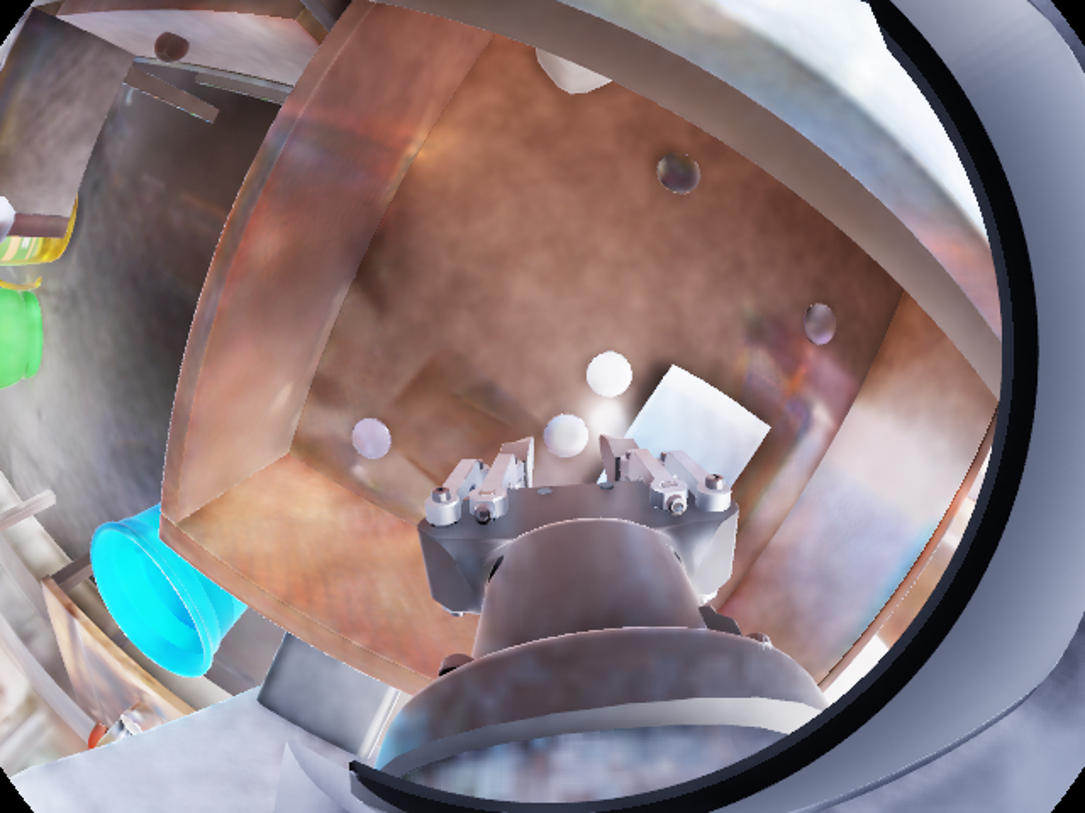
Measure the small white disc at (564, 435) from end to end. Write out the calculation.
Real size ≈ 2.4 cm
Edges: (544, 435), (588, 435)
Size in the image = 588 - 544 = 44 px
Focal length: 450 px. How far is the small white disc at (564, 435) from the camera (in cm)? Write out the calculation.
Distance = focal length × real size / size in the image = 450 × 2.4 / 44 = 24.5 cm
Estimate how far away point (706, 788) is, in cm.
1.1
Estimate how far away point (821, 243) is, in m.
0.224
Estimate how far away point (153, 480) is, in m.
0.844
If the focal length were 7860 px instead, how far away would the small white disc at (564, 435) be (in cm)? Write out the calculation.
Distance = focal length × real size / size in the image = 7860 × 2.4 / 44 = 428.7 cm
